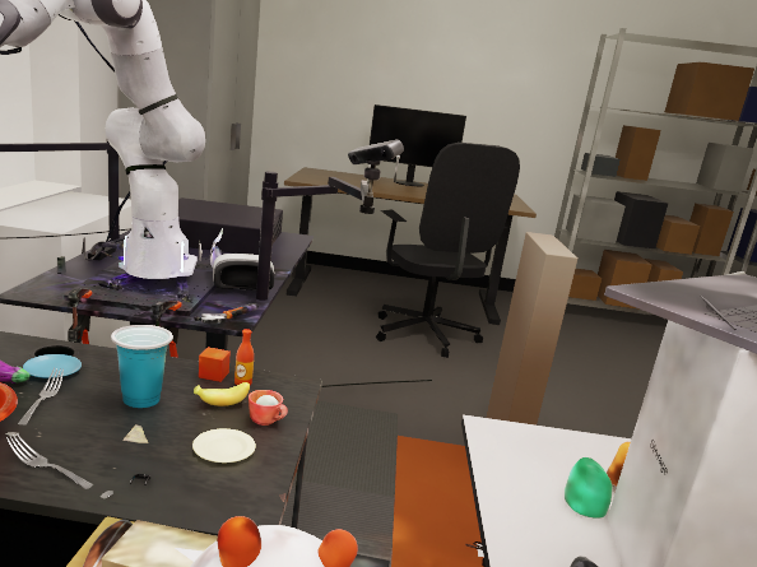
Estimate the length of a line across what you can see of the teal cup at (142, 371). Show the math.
Actual span ≈ 14.5 cm
Opposite edges: (142, 324), (142, 407)
Span in pixels = 407 − 324 = 83 px
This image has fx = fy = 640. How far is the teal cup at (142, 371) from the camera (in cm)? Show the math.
Depth = focal length × actual span ÷ span in pixels = 640 × 14.5 ÷ 83 = 111.8 cm
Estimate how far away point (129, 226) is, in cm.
271.0
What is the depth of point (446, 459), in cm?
247.3
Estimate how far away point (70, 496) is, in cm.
86.3
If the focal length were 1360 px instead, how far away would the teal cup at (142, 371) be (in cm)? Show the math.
Depth = focal length × actual span ÷ span in pixels = 1360 × 14.5 ÷ 83 = 237.6 cm
